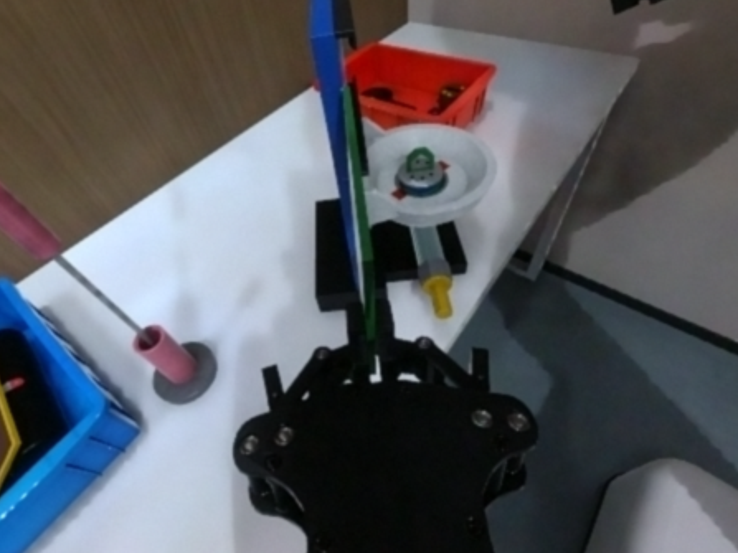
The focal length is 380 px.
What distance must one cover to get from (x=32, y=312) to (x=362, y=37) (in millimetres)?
774

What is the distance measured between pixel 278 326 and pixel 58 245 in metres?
0.23

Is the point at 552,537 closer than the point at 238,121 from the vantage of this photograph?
No

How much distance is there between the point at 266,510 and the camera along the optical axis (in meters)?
0.12

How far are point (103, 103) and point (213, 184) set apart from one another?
17.4cm

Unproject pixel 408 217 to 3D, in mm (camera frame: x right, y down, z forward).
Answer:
(33, -54, 329)

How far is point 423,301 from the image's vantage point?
42.4 centimetres

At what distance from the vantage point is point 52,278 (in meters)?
0.48

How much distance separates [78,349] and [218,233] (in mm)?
207

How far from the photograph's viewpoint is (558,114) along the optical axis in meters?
0.61

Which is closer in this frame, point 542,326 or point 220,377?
point 220,377

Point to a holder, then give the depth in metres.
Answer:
(174, 373), 0.357 metres

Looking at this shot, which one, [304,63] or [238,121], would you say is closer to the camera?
[238,121]

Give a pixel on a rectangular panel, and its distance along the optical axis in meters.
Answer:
[360,220], 0.136 meters

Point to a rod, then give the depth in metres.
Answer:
(0, 215), 0.194 metres

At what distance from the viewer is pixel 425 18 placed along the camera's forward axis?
33.90 inches

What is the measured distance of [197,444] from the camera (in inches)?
13.87

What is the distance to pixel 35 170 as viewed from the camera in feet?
1.44

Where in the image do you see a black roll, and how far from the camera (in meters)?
(15,350), 0.376 meters

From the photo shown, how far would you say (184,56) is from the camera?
51.3cm

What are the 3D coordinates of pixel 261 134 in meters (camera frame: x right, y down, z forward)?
(-0.194, -0.258, 0.647)
